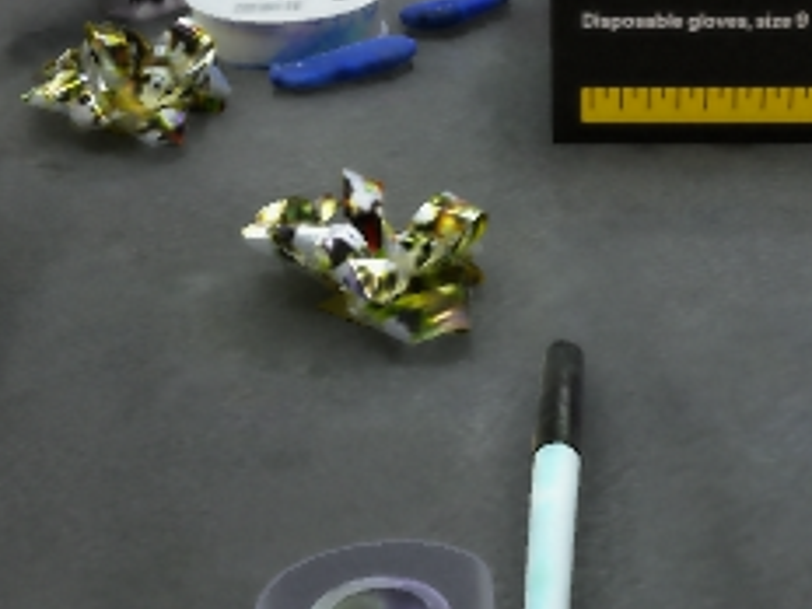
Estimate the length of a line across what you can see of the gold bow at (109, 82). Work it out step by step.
Physical size ≈ 7.0 cm
Edge pixels: (35, 82), (227, 82)
Apparent size = 227 - 35 = 192 px
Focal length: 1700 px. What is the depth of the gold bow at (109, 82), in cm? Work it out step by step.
Depth = focal length * physical size / apparent size = 1700 * 7.0 / 192 = 62.0 cm
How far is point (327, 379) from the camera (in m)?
0.473
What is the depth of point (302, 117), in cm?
63.6
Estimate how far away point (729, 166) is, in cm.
59.1
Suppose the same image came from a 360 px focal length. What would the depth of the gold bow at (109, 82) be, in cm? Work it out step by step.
Depth = focal length * physical size / apparent size = 360 * 7.0 / 192 = 13.1 cm
